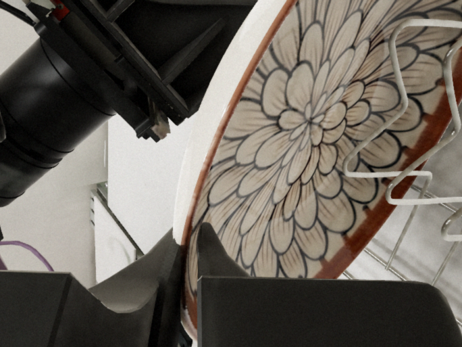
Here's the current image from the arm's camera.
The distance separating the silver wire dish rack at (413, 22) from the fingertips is 0.132 m.
